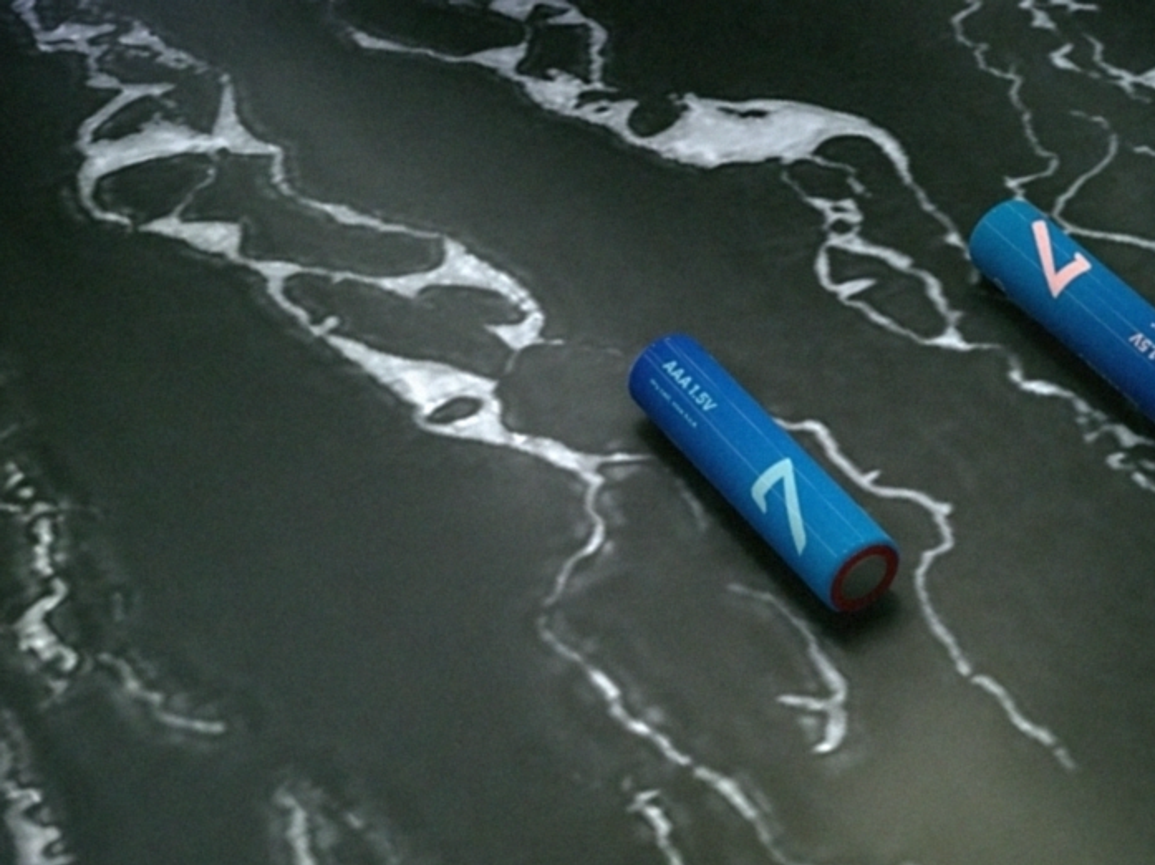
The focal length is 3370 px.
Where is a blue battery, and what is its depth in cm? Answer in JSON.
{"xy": [1150, 372], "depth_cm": 39.5}
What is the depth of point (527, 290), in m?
0.424
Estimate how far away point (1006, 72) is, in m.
0.453
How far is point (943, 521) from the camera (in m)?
0.390
